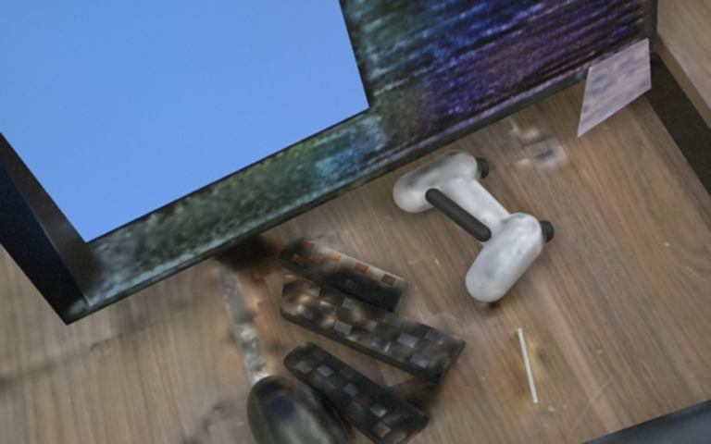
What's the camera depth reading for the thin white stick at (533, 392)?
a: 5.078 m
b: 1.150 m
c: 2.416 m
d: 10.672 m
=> b: 1.150 m
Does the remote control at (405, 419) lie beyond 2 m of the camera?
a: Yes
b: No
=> b: No
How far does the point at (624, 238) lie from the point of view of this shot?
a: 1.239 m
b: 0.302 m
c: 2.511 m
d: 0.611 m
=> a: 1.239 m
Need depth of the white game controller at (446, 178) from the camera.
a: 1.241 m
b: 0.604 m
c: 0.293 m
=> a: 1.241 m
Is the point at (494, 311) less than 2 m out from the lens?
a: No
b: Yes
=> b: Yes
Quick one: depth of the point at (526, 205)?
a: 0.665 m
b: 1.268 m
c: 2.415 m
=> b: 1.268 m
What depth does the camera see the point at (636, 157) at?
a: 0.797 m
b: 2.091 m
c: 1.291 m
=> c: 1.291 m
